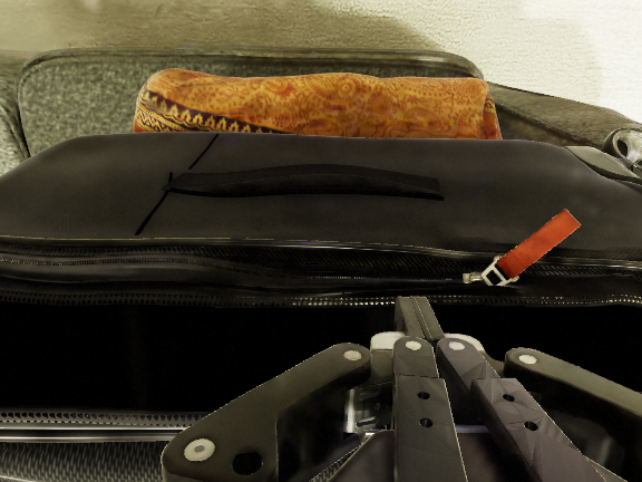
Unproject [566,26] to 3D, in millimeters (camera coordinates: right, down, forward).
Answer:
(537, -468, 885)

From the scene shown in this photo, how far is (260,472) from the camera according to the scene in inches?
3.05

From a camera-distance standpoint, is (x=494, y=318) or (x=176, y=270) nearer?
(x=176, y=270)

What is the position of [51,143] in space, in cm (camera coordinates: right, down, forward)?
(-31.5, -11.5, 51.4)

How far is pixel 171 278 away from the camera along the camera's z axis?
183 millimetres

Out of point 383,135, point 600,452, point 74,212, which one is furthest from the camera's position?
point 383,135

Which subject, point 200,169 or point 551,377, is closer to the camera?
point 551,377

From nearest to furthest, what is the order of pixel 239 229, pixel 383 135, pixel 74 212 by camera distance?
pixel 239 229 → pixel 74 212 → pixel 383 135

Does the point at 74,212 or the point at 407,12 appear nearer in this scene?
the point at 74,212

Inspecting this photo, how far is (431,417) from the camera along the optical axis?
0.279 feet

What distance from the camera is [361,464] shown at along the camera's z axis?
8.2cm

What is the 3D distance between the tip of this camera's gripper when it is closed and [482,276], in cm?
4.7

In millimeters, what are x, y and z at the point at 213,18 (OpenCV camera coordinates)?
(-218, -454, 872)

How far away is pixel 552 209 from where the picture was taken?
25.0 cm

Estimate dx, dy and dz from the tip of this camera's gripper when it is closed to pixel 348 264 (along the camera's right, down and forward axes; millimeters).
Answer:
(-22, -20, 34)

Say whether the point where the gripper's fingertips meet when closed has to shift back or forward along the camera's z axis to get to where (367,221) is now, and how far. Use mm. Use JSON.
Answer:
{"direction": "forward", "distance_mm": 58}

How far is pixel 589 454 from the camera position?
102 mm

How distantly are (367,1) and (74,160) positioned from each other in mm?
737

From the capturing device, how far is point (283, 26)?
88.0 centimetres

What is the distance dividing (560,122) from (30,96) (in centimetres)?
61.6

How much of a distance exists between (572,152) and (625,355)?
17.0 centimetres

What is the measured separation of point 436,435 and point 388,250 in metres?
0.119

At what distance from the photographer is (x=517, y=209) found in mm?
248

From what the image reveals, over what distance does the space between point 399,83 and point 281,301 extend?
0.292 m

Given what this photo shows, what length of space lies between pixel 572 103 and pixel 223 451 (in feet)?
2.053

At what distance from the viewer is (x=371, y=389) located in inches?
4.56

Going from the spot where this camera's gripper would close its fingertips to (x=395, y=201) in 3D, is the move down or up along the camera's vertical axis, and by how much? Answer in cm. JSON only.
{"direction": "up", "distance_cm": 5.5}
